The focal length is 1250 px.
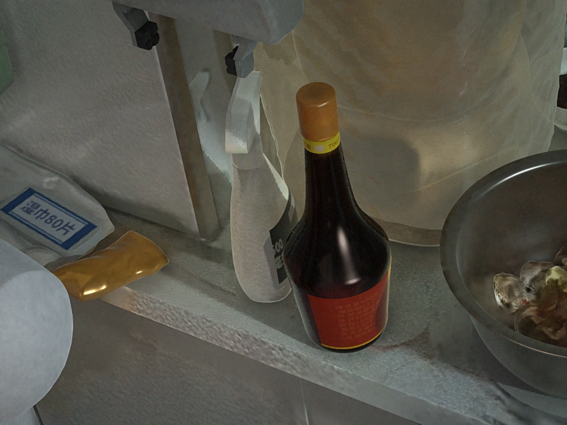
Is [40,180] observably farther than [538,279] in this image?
Yes

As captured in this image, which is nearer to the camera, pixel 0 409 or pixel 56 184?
pixel 0 409

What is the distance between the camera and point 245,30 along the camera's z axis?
0.916 m

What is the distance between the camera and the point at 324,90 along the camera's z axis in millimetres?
994

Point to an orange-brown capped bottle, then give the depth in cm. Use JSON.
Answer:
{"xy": [316, 129], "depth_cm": 99.8}

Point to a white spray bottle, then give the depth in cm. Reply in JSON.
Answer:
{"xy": [254, 268], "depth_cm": 117.4}

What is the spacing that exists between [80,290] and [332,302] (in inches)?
10.12

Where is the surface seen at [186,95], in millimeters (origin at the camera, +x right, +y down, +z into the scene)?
(-91, -110, 1176)

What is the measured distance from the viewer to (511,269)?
1.186m

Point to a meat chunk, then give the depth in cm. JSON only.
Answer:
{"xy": [512, 296], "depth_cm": 114.3}

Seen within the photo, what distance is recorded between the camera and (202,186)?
1244 millimetres

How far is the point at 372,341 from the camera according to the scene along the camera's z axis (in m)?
1.145

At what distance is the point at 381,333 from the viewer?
1.150m

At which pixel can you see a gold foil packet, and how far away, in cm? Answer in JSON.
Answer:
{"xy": [92, 275], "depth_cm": 119.7}

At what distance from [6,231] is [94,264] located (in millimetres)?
132

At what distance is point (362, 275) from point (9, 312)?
44.3 centimetres

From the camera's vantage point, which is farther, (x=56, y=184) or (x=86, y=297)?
(x=56, y=184)

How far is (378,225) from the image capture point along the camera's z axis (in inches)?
43.66

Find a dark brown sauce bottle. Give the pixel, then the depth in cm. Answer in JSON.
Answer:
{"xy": [320, 262], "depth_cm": 107.2}

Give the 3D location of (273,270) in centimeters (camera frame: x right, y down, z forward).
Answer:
(-0.9, 5.5, 118.1)

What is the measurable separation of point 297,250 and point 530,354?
0.711 ft

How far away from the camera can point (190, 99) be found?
118.3cm
